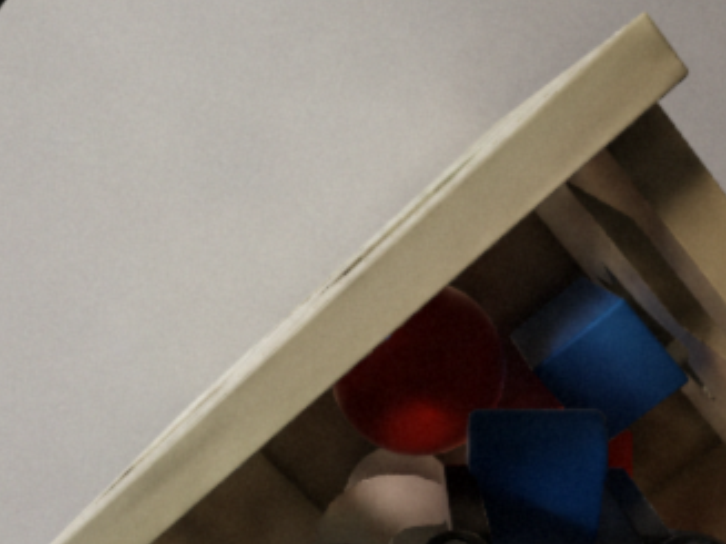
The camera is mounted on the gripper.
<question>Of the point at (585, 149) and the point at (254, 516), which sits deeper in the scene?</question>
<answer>The point at (254, 516).</answer>
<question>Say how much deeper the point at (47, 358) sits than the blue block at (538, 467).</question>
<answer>0.097 m.</answer>
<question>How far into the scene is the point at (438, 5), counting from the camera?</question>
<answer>0.230 m.</answer>
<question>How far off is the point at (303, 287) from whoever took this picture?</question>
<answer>0.242 m.</answer>
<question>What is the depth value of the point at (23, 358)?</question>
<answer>0.248 m.</answer>
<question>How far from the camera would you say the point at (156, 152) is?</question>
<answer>0.238 m.</answer>
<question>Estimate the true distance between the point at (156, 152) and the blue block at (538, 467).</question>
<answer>0.156 m.</answer>
